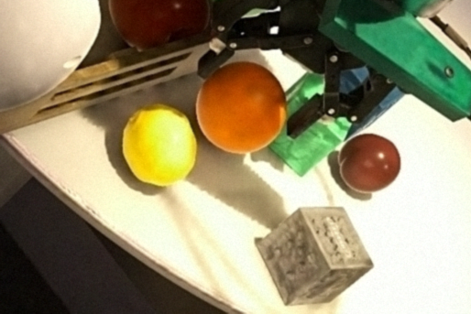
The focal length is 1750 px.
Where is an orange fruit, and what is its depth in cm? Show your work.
Location: (249, 124)
Endpoints: (209, 139), (274, 75)
Span in pixels = sqrt((274 - 209)^2 + (139 - 75)^2) = 91 px
Real span ≈ 7.2 cm
Depth = focal length * real span / span in pixels = 1750 * 7.2 / 91 = 138.5 cm
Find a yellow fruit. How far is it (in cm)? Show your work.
Location: (170, 139)
Endpoints: (159, 104), (159, 185)
Span in pixels = 185 - 104 = 81 px
Real span ≈ 5.9 cm
Depth = focal length * real span / span in pixels = 1750 * 5.9 / 81 = 127.5 cm
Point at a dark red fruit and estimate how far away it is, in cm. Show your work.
Location: (377, 170)
Endpoints: (339, 163), (401, 163)
Span in pixels = 401 - 339 = 62 px
Real span ≈ 5.3 cm
Depth = focal length * real span / span in pixels = 1750 * 5.3 / 62 = 149.6 cm
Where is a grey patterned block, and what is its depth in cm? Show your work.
Location: (295, 246)
Endpoints: (271, 277), (357, 232)
Span in pixels = sqrt((357 - 271)^2 + (277 - 232)^2) = 97 px
Real span ≈ 7.5 cm
Depth = focal length * real span / span in pixels = 1750 * 7.5 / 97 = 135.3 cm
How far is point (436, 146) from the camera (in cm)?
164.0
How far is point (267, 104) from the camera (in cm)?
135.7
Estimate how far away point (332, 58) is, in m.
1.329
